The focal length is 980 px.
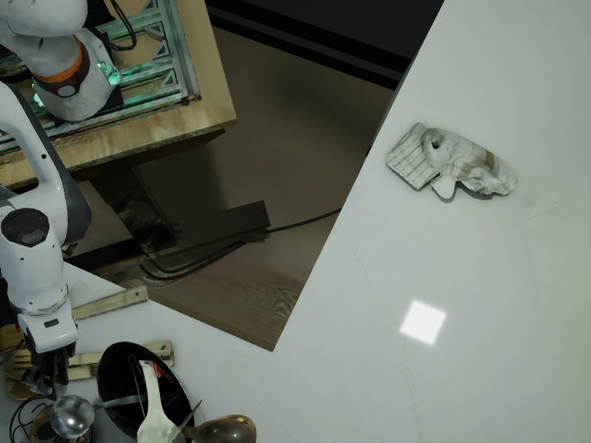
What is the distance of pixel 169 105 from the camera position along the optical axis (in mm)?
2116

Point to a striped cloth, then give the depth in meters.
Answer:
(411, 156), 1.764 meters

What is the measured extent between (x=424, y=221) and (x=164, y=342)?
50.1 cm

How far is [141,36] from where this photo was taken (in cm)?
219.6

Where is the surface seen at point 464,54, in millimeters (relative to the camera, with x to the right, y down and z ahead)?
(316, -312, 1841)

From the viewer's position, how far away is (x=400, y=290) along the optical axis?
5.547 ft

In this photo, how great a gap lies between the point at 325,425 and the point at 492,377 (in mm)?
286

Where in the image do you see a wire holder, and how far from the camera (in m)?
[12,419], 1.614 m

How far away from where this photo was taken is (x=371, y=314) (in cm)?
168.2

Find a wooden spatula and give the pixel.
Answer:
[115,298]

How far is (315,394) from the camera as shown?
164.5 centimetres

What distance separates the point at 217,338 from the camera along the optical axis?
1.704 meters

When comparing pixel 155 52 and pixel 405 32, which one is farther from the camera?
pixel 405 32

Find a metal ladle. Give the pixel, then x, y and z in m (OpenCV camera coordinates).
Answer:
[76,421], at (-0.336, 0.306, 1.508)

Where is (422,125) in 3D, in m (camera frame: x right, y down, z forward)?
(0.230, -0.174, 1.785)

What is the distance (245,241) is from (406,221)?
1.046 m

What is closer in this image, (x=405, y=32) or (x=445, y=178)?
(x=445, y=178)

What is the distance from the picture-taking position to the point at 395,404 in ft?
5.315

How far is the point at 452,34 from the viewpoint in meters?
1.861

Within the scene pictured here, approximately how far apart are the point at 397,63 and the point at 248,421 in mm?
1677

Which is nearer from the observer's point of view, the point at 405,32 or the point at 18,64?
the point at 18,64
